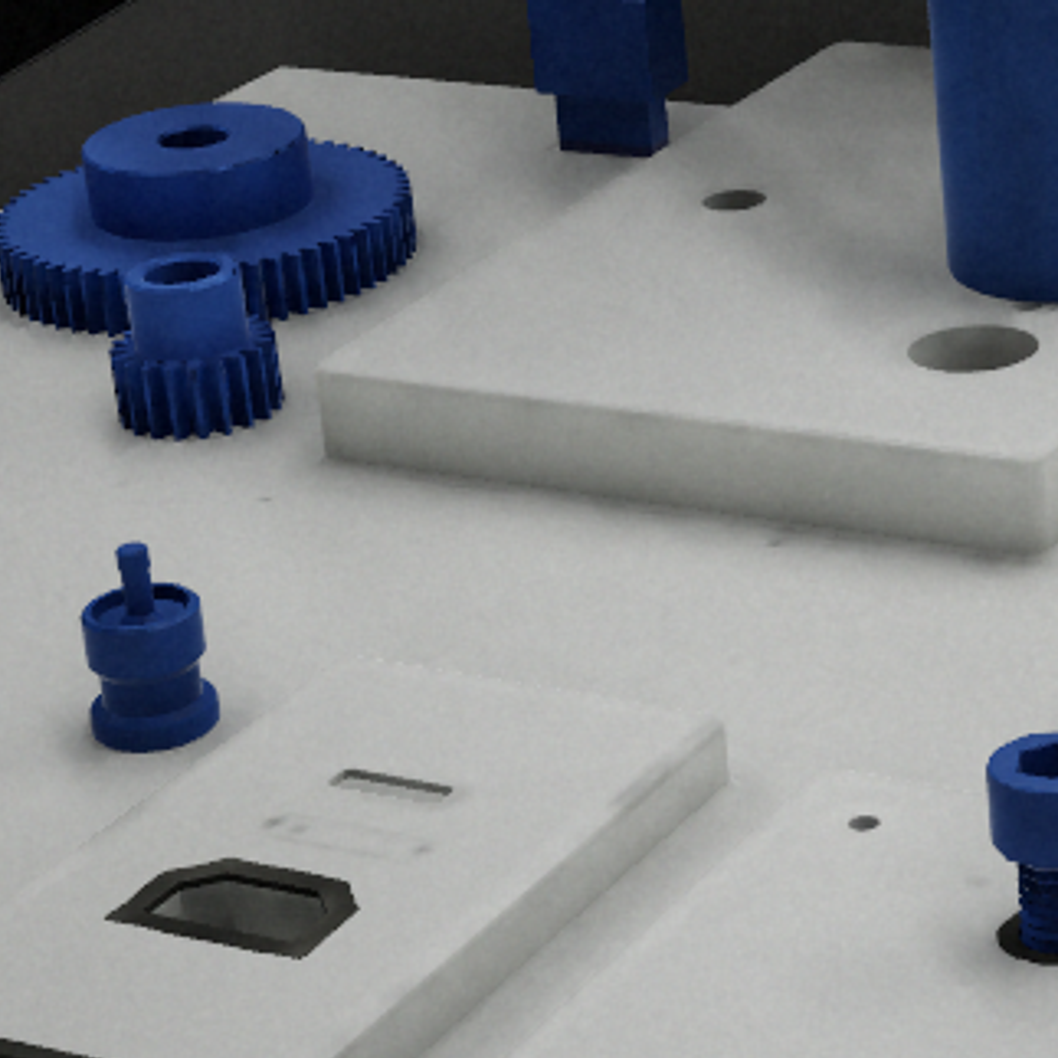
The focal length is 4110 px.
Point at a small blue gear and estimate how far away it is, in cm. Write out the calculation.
Position in the image: (201, 352)
Edges: (111, 356), (274, 333)
Size in the image = sqrt((274 - 111)^2 + (356 - 333)^2) = 165 px
True size ≈ 2.2 cm
Depth = focal length * true size / size in the image = 4110 * 2.2 / 165 = 54.8 cm
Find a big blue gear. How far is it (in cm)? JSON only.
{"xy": [73, 257], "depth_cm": 60.0}
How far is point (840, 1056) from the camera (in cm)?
37.7
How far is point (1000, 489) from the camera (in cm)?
49.5
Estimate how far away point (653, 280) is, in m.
0.559
